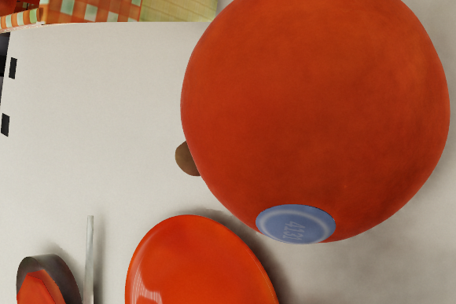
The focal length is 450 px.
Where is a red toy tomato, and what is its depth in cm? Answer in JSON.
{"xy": [293, 133], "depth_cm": 10.1}
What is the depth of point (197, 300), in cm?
21.4
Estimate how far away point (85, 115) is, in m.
0.27
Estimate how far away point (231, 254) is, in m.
0.20
